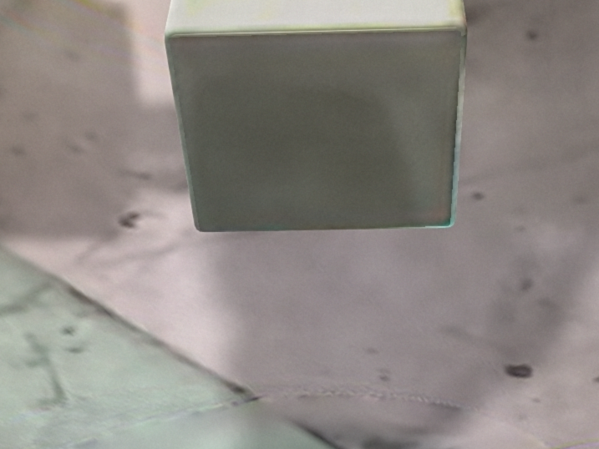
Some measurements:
1. Give the depth of the small rectangular box near column 342, row 18 relative to the camera. I need it in m.
0.131
2. camera to the spot at column 552, row 122 distance pls
I need it in m.
0.232
3. Estimate the true distance between the spot at column 552, row 122 and the small rectangular box near column 342, row 18. I need it in m.
0.112
4. What's the camera depth reading for the spot at column 423, row 307, in m?
0.273
5. Please give distance of the spot at column 423, row 307 from the spot at column 485, row 232. I need it in m.
0.029
